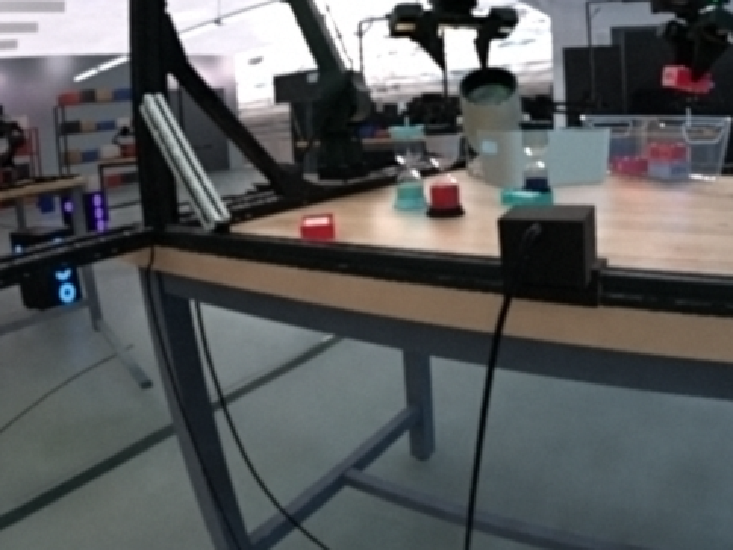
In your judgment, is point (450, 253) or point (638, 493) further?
point (638, 493)

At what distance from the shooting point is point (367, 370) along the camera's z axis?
1.938 metres

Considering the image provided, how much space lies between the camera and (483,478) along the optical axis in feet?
4.152

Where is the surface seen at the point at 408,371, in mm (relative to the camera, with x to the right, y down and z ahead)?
(101, 241, 1304)

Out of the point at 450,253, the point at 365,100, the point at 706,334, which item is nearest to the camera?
the point at 706,334

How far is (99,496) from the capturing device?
1.255m

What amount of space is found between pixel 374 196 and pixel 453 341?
1.351ft

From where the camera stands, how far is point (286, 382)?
6.197 ft

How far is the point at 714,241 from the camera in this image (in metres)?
0.389

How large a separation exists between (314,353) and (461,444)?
84.8 centimetres

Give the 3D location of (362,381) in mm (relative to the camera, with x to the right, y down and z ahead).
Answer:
(-17, 375, 1859)

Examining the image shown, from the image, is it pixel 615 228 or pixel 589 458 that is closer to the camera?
pixel 615 228

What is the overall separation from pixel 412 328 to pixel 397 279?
0.321 feet

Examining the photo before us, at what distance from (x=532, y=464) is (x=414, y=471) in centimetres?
30.9

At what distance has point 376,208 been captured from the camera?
686mm

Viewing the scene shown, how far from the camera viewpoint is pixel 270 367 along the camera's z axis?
201.6 centimetres

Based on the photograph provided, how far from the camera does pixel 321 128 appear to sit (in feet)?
2.618
